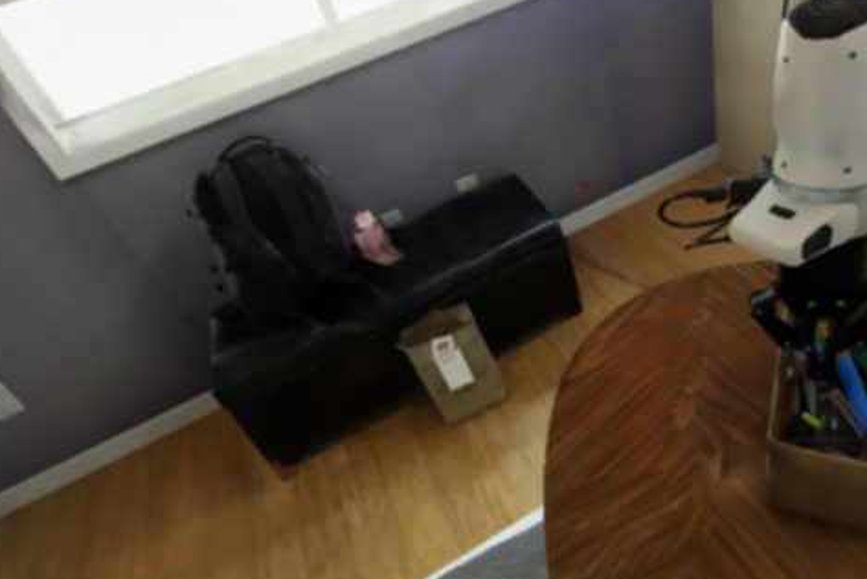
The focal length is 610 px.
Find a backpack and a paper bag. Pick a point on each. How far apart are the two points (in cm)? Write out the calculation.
Backpack: at (265, 212), depth: about 185.3 cm
Paper bag: at (441, 335), depth: about 185.0 cm
Offset in the image plane: about 65.8 cm
Depth offset = 185.3 - 185.0 = 0.3 cm
Distance = sqrt(offset in the image plane^2 + depth offset^2) = sqrt(65.8^2 + 0.3^2) = 65.8 cm
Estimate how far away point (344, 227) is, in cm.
221.8
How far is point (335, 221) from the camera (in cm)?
202.5
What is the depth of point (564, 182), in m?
2.555
